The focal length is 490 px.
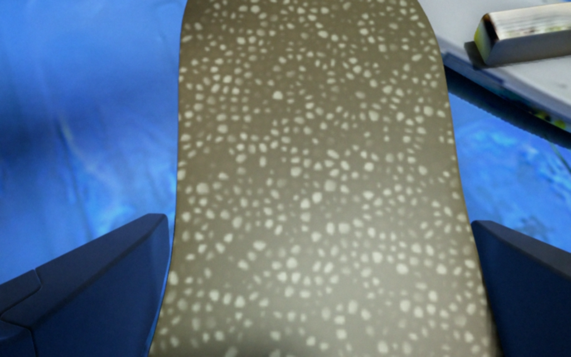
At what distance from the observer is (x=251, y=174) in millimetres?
106

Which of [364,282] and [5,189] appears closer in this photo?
[364,282]

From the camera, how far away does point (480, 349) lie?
9.3cm

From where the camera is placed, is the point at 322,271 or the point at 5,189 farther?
the point at 5,189

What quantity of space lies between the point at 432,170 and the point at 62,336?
0.079 meters

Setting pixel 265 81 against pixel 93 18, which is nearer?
pixel 265 81

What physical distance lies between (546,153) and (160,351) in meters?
0.132

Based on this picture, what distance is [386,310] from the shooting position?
0.095 m

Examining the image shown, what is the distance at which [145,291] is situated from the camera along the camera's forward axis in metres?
0.092

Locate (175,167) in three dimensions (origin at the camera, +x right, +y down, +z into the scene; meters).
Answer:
(-0.034, -0.004, 0.153)

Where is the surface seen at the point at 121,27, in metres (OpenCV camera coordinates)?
(-0.058, -0.054, 0.175)

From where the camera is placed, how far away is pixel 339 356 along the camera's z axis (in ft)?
0.300

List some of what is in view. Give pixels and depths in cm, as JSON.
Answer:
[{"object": "small pale block", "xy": [538, 23], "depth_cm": 14.6}]

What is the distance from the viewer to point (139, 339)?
0.296 ft

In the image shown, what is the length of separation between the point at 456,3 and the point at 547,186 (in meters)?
0.067

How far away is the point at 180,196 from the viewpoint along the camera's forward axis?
10.3 cm

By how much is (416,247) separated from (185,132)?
0.055 m

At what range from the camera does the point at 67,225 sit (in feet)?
0.474
